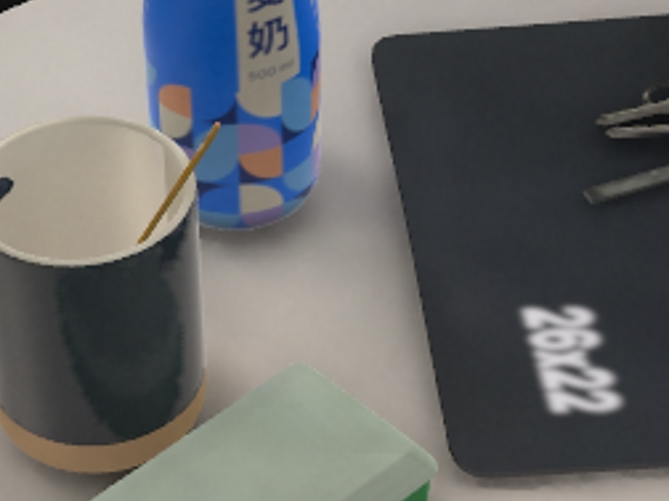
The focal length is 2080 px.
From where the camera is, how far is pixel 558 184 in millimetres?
841

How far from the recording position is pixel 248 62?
0.769 m

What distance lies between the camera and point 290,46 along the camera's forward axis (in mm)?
775

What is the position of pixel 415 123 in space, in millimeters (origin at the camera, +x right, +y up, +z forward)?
(34, 53, 875)

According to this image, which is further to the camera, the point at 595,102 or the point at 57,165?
the point at 595,102

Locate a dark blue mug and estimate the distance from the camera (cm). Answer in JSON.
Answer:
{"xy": [134, 385], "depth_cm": 70.7}

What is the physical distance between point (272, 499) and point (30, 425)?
0.321 feet

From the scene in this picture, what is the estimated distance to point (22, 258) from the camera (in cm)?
66.7

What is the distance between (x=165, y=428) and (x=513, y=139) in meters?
0.219

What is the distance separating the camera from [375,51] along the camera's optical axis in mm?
915

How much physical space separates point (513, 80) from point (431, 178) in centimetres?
8.0

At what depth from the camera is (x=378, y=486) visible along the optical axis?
691 mm

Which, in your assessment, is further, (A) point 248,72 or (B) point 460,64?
(B) point 460,64

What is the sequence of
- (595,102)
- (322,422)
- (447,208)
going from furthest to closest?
(595,102) → (447,208) → (322,422)

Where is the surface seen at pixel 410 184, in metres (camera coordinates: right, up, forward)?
(0.030, 0.027, 0.840)

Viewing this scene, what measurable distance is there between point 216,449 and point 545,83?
10.87 inches

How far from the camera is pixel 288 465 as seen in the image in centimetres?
69.2

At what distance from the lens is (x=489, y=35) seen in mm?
925
